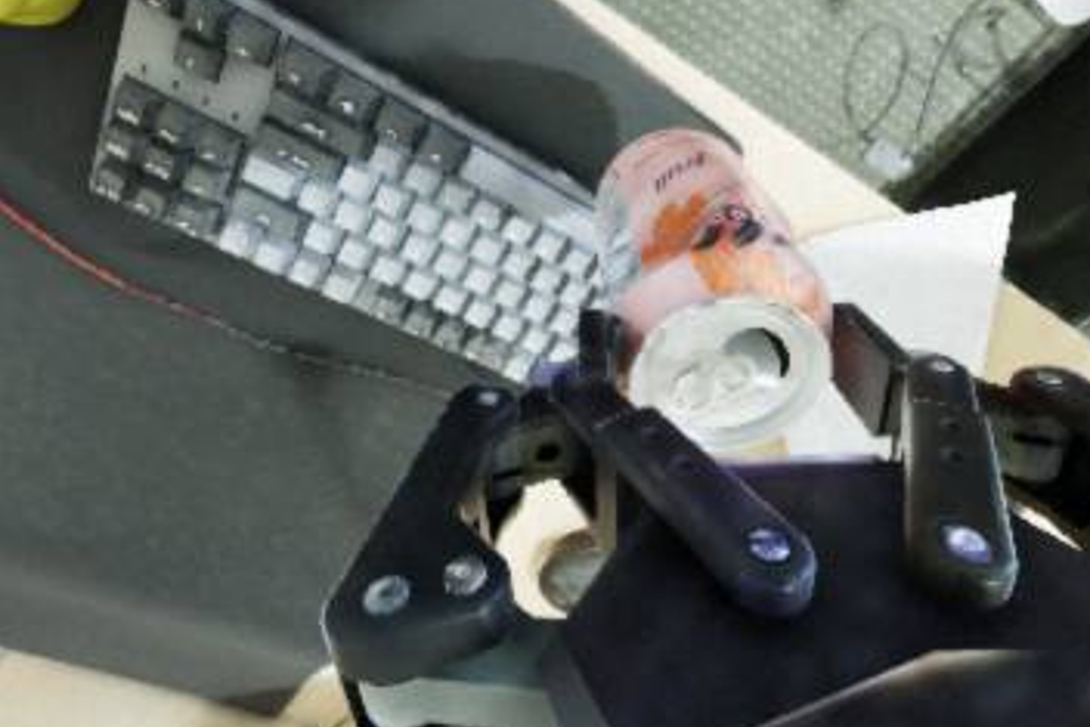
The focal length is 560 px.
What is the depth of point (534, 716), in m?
0.072
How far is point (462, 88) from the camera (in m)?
0.299
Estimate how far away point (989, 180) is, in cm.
101.5
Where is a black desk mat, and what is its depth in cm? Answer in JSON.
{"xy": [4, 459], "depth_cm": 44.3}
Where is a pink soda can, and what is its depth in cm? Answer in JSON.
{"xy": [735, 382], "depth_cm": 15.5}
